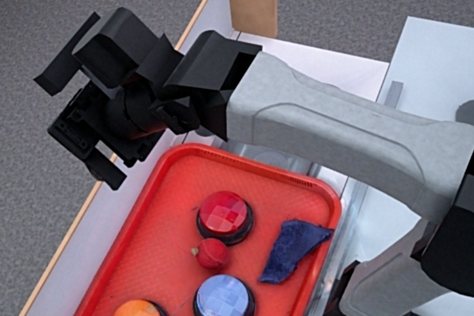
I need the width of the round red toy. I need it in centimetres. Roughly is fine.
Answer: 5 cm
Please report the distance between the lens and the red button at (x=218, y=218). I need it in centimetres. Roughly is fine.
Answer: 96 cm
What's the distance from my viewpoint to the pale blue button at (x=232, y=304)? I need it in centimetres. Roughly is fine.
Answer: 88 cm
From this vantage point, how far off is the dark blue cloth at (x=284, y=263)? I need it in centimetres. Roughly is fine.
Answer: 92 cm
